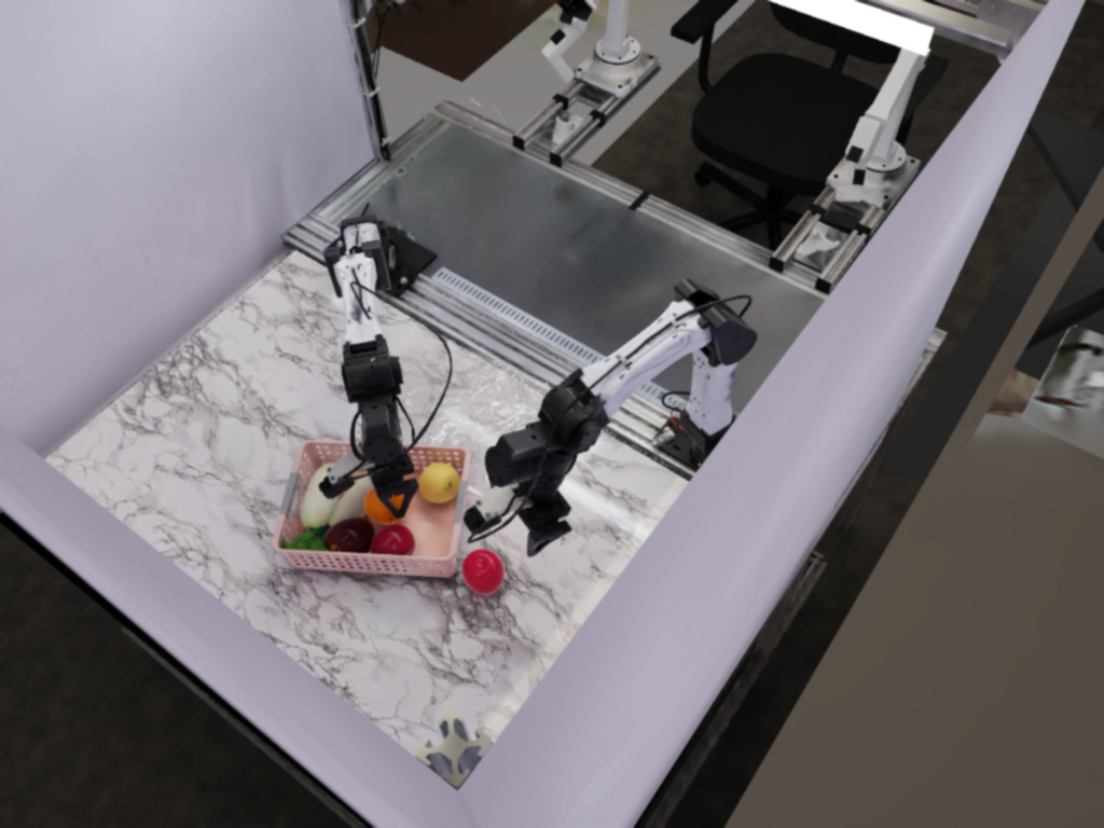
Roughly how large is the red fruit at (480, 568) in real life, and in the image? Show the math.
Actual size ~ 7.2 cm
Endpoints: (466, 555), (499, 587)
Size in the image = sqrt((499 - 466)**2 + (587 - 555)**2) = 46 px
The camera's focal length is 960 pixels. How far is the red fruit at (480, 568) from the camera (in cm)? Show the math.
Depth = focal length * actual size / size in the image = 960 * 7.2 / 46 = 150.3 cm
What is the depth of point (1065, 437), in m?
1.678
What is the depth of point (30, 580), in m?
2.436
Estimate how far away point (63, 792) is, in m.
2.139
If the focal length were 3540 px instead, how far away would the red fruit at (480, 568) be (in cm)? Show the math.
Depth = focal length * actual size / size in the image = 3540 * 7.2 / 46 = 554.1 cm
